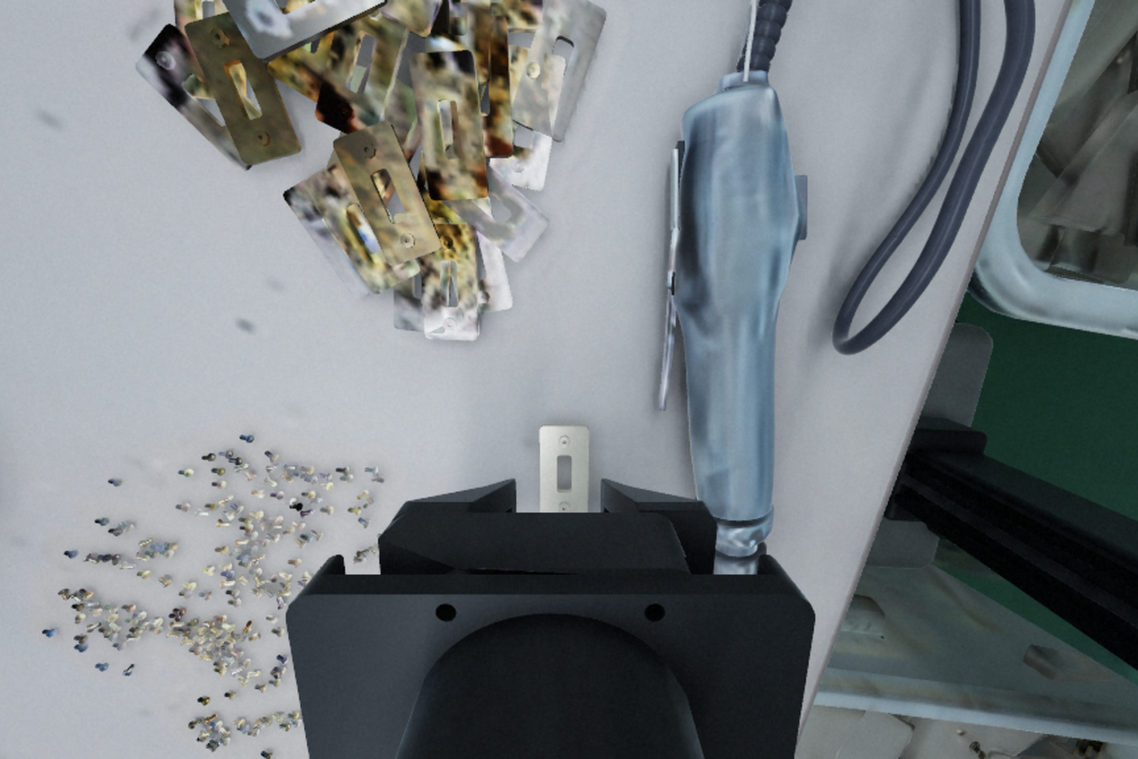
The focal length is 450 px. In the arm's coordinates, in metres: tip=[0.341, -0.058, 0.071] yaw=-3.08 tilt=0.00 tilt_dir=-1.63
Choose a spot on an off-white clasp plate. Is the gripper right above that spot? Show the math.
Off-white clasp plate: at (549, 448)
Where the gripper would land: (559, 471)
Error right in the picture ≈ -0.004 m
Error up in the picture ≈ 0.013 m
Picture right, in the arm's axes = (cos(yaw), sin(yaw)) = (cos(-3.08), sin(-3.08)) = (-0.998, -0.062)
Picture up, in the arm's axes = (-sin(yaw), cos(yaw)) = (0.062, -0.998)
Move = error right × picture right + error up × picture up = -0.004 × (-0.998, -0.062) + 0.013 × (0.062, -0.998) = (0.005, -0.013) m
Goal = tip + move = (0.341, -0.058) + (0.005, -0.013) = (0.346, -0.071) m
Distance to move = √(0.005² + (-0.013)²) = 0.014 m
Lined up (within 0.02 m)? 0.014 < 0.02, so yes
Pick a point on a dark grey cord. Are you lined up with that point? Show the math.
Dark grey cord: at (967, 74)
Where the gripper would land: (559, 471)
Error right in the picture ≈ 0.155 m
Error up in the picture ≈ 0.165 m
Picture right, in the arm's axes = (cos(yaw), sin(yaw)) = (cos(-3.08), sin(-3.08)) = (-0.998, -0.062)
Picture up, in the arm's axes = (-sin(yaw), cos(yaw)) = (0.062, -0.998)
Move = error right × picture right + error up × picture up = 0.155 × (-0.998, -0.062) + 0.165 × (0.062, -0.998) = (-0.144, -0.174) m
Goal = tip + move = (0.341, -0.058) + (-0.144, -0.174) = (0.197, -0.232) m
Distance to move = √((-0.144)² + (-0.174)²) = 0.226 m
Lined up (within 0.02 m)? 0.226 ≥ 0.02, so no
